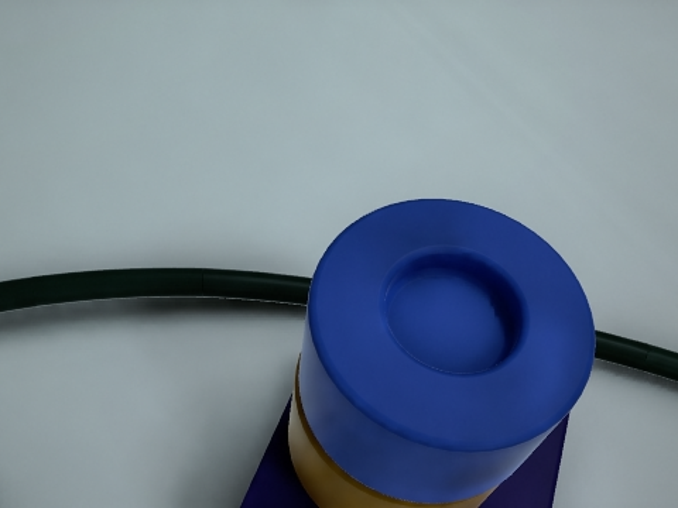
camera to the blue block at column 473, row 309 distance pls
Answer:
approx. 0.103 meters
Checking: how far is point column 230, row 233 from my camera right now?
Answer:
approx. 0.187 meters
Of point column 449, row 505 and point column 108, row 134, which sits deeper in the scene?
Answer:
point column 108, row 134
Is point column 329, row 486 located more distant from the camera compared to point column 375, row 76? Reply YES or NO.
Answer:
NO
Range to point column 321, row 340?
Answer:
approx. 0.091 meters
